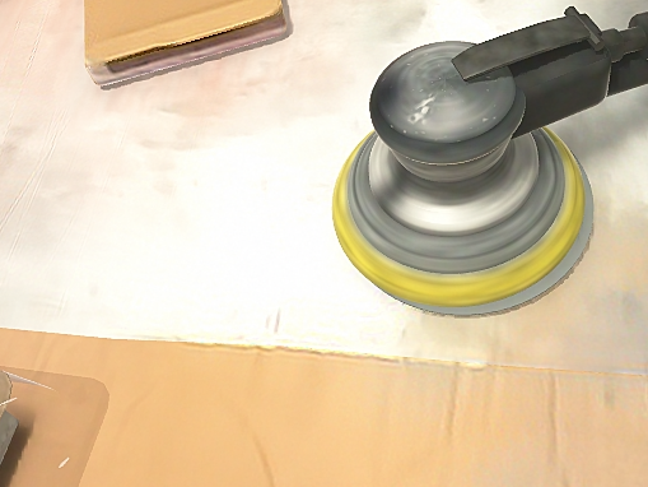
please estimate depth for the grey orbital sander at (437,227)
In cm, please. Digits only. 32.4
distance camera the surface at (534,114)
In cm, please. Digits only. 31.2
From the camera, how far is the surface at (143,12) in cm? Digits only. 45.9
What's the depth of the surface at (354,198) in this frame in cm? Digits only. 35.3
